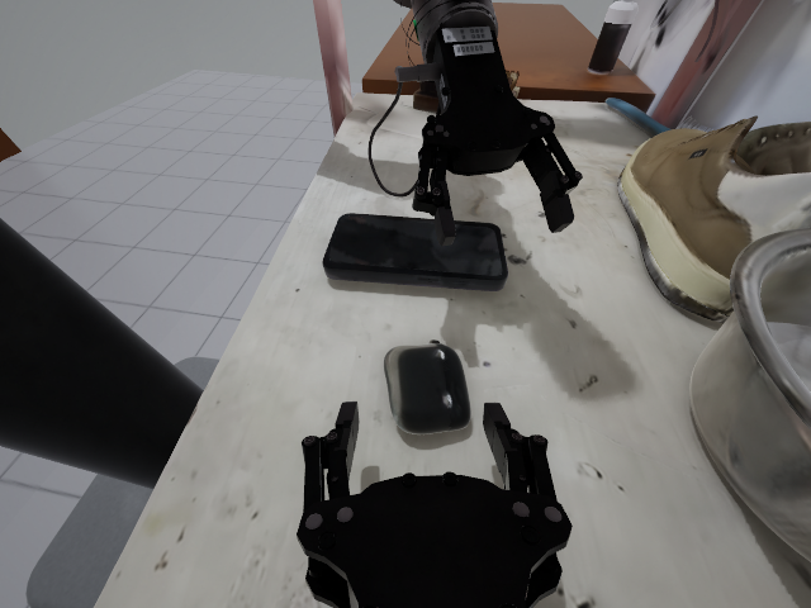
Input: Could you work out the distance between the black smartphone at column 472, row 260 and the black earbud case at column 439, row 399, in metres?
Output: Somewhere around 0.134m.
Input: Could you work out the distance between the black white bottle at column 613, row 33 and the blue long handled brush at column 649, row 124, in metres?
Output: Somewhere around 0.252m.
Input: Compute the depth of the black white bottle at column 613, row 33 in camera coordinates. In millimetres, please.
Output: The black white bottle at column 613, row 33 sits about 590mm away.
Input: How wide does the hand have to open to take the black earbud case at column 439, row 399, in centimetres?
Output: It's about 5.3cm across.
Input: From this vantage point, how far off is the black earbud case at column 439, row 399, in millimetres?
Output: Roughly 196mm.
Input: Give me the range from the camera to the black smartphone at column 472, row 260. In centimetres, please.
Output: About 27.8cm from the camera.
